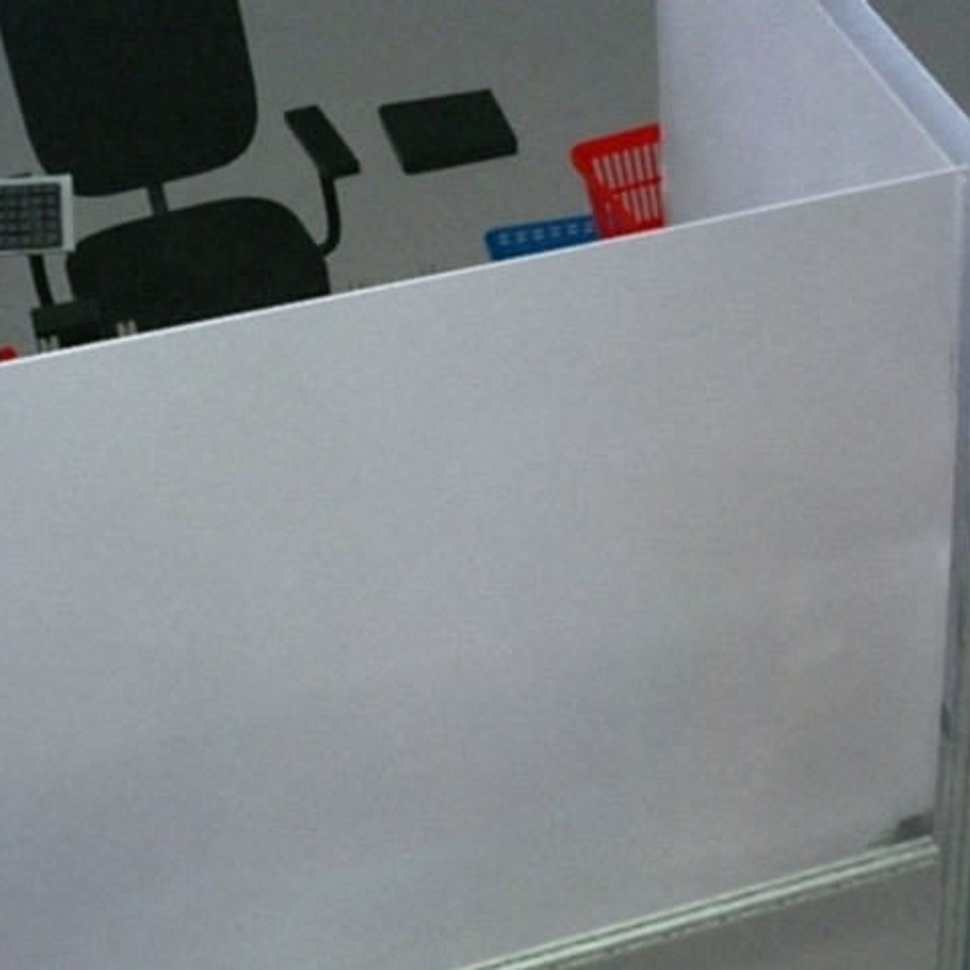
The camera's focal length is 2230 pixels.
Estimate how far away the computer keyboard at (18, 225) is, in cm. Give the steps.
Physical size ≈ 9.8 cm
Opposite edges: (16, 184), (20, 249)
Size in the image = sqrt((20 - 16)^2 + (249 - 184)^2) = 65 px
Depth = focal length * physical size / size in the image = 2230 * 9.8 / 65 = 336.2 cm
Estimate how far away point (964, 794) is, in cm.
290.7
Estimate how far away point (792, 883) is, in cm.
291.3
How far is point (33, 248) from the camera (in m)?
3.31
